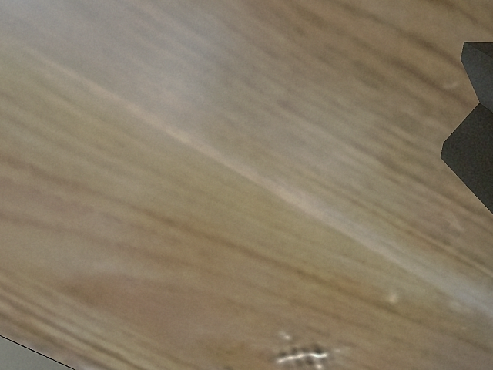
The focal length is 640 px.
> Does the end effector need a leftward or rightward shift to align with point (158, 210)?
left
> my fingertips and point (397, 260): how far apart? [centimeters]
17.6 cm
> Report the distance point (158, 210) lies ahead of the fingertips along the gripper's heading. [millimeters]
106 mm
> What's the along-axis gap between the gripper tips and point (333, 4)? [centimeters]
11.6 cm
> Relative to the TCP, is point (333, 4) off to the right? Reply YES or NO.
YES
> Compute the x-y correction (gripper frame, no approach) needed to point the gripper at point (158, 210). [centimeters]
1.1 cm to the left; 8.5 cm down
